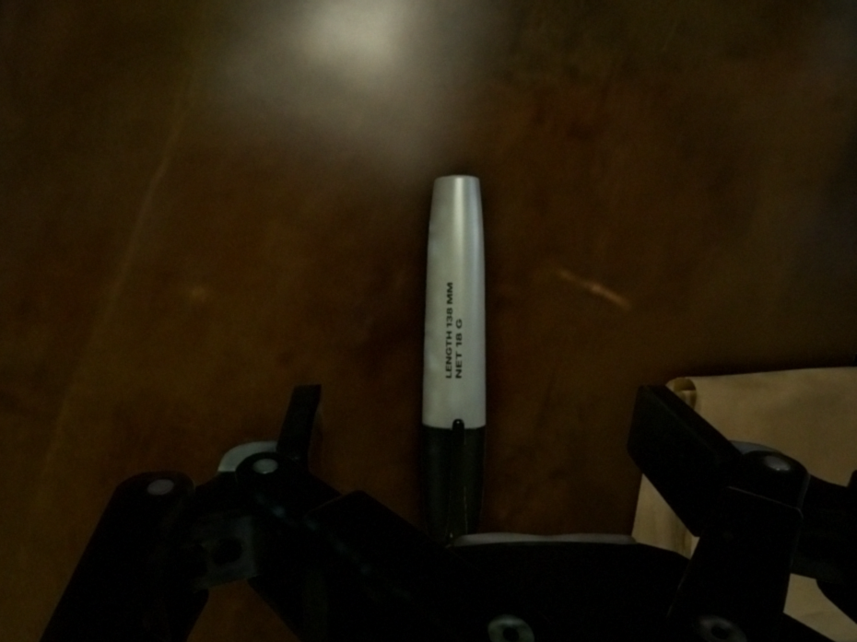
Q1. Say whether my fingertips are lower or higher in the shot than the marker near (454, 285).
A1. The fingertips are lower in the shot.

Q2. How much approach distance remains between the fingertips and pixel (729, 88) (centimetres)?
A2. 6.3 centimetres forward.

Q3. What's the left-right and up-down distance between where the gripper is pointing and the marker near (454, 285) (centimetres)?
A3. The move is 0.1 centimetres left and 2.6 centimetres up.

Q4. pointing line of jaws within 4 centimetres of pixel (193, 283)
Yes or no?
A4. no

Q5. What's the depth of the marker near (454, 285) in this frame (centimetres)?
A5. 19.0 centimetres.

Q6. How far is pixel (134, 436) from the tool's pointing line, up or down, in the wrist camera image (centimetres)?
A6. Approximately 3.0 centimetres down.

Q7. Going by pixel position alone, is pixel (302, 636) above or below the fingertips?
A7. In the 2D image, pixel (302, 636) is below the fingertips.

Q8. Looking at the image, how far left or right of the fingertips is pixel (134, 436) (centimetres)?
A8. From here, 11.6 centimetres left.

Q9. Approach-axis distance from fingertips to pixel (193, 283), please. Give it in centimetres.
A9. About 4.6 centimetres, forward only.

